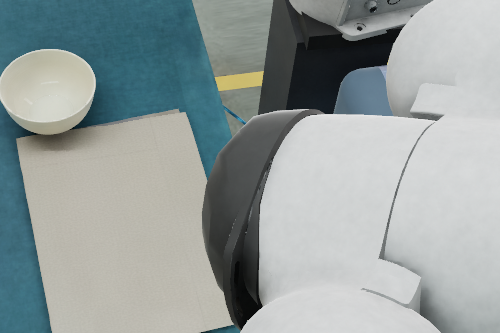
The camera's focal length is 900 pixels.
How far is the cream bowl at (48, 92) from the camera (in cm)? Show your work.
True size ≈ 11.9 cm
Opposite edges: (0, 79), (91, 102)
Size in pixels = √((91 - 0)² + (102 - 79)²) = 94 px
Depth = focal length × true size / size in pixels = 900 × 11.9 / 94 = 113.9 cm
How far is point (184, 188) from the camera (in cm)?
106.8
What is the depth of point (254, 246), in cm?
40.4
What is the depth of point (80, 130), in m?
1.113
